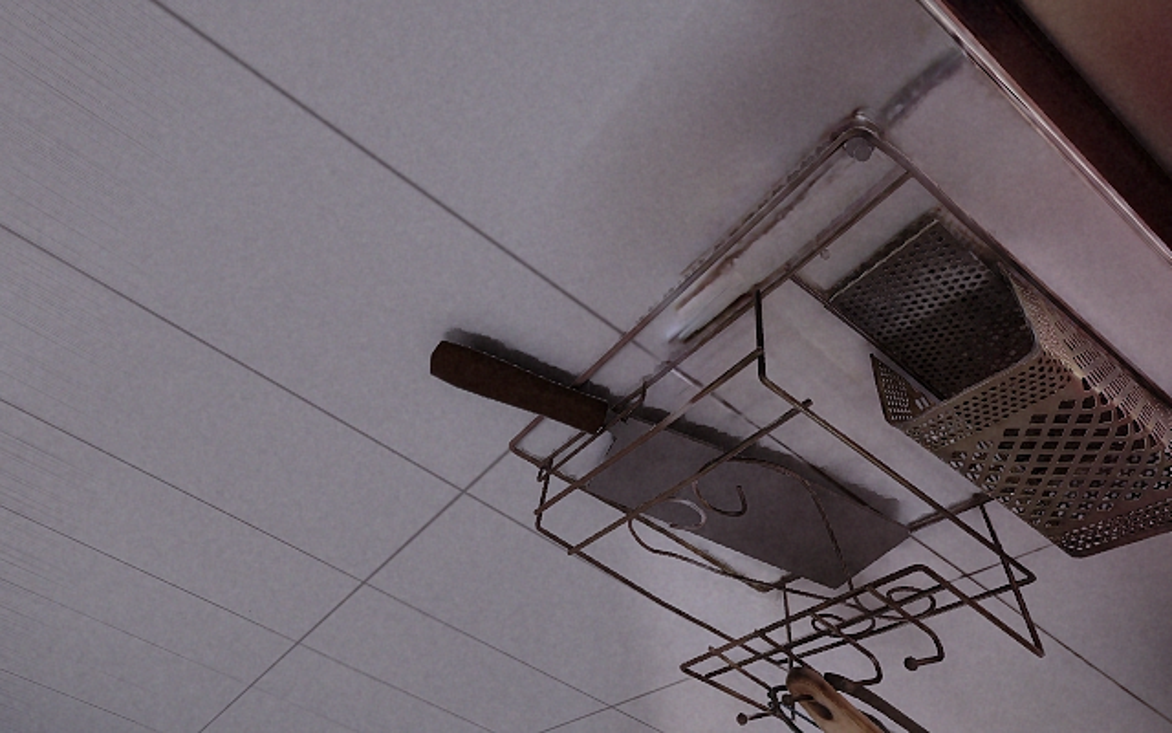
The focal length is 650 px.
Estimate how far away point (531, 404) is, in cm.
38.3
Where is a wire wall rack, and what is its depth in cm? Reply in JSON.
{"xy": [857, 149], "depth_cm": 26.6}
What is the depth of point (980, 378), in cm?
33.8
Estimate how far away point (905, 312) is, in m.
0.320
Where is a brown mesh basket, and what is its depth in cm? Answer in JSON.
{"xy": [1132, 435], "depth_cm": 27.5}
